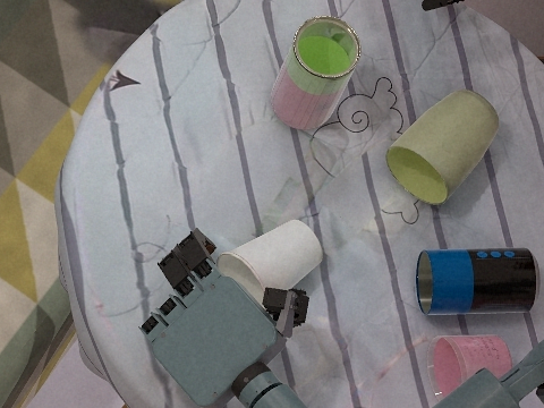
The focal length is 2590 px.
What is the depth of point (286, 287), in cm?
261.5
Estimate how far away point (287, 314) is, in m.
2.467
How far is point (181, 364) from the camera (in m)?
2.500
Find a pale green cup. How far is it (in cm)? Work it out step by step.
Pixel: (450, 149)
Edge pixels: (404, 188), (489, 102)
Apparent size = sqrt((489 - 404)^2 + (188 - 102)^2) = 121 px
Actual size ≈ 12.7 cm
Depth = focal length * actual size / apparent size = 2590 * 12.7 / 121 = 271.8 cm
